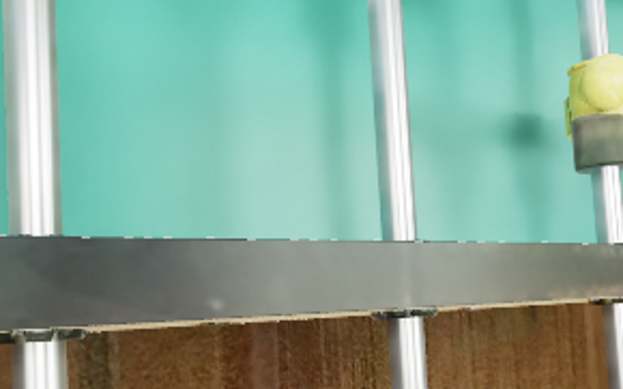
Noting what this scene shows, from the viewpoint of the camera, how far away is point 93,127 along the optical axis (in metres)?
0.35

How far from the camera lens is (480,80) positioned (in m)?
0.48

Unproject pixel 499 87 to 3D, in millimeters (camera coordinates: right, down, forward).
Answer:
(121, -69, 492)

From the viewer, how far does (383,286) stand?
28.3cm

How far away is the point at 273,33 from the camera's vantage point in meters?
0.41

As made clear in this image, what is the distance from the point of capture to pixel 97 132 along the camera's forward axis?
1.147ft

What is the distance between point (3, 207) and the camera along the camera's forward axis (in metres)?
0.32

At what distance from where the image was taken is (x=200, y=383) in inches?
44.33

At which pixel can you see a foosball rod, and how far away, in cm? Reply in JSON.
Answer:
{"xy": [26, 26], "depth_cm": 25.8}

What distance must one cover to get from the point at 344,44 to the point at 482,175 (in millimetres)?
119

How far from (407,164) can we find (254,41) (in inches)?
4.57

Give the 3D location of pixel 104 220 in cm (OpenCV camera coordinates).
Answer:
(-8.9, 1.2, 34.4)

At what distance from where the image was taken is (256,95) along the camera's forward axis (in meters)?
0.40

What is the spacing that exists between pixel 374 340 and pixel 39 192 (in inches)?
43.25

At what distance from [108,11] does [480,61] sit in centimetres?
23.2
